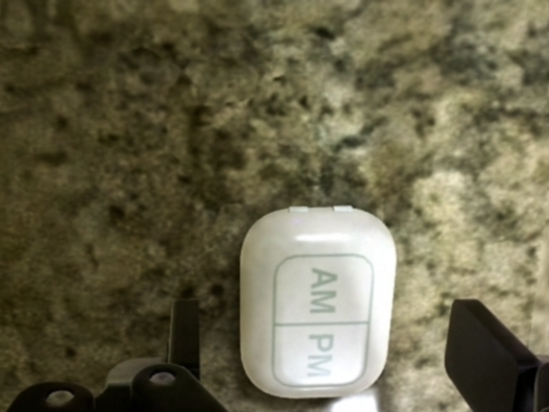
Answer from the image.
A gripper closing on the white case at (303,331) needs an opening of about 4.3cm.
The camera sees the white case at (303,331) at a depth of 17.6cm.
